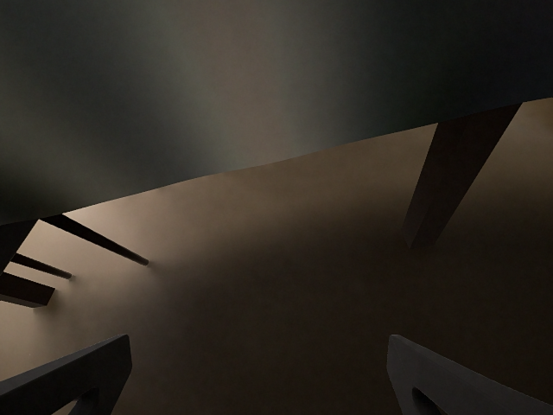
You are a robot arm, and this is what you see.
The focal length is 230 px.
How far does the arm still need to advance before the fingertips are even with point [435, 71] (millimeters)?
159 mm.
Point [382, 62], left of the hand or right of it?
Right.
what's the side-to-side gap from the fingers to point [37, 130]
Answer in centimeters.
Left: 23.1 cm.
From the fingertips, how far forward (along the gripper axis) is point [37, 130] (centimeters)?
16.9 cm.
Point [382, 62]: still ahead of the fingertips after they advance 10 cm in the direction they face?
Yep.
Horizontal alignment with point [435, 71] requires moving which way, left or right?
Right.
